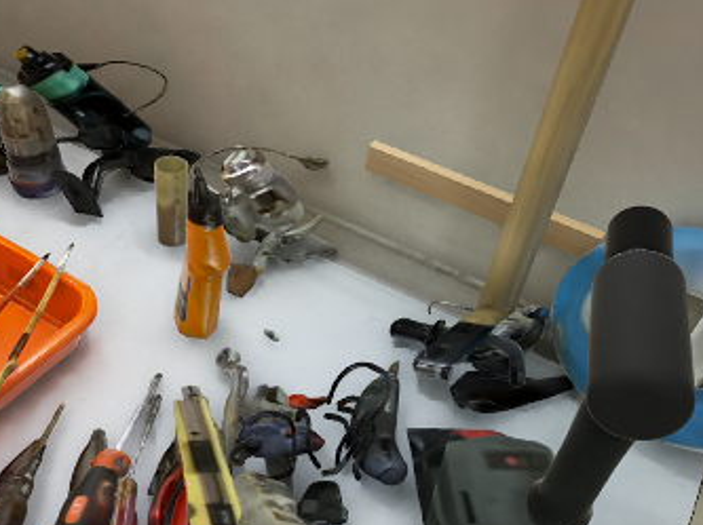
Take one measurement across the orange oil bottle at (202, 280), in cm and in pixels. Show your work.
Physical size ≈ 3.6 cm
Edge pixels: (179, 277), (221, 284)
Apparent size = √((221 - 179)² + (284 - 277)²) = 43 px
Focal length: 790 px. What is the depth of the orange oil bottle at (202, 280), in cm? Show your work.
Distance = focal length × physical size / apparent size = 790 × 3.6 / 43 = 66.1 cm
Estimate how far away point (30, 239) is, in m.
0.729
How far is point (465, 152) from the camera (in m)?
0.684
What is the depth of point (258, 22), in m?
0.720
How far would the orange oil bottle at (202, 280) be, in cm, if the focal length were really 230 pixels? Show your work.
Distance = focal length × physical size / apparent size = 230 × 3.6 / 43 = 19.3 cm
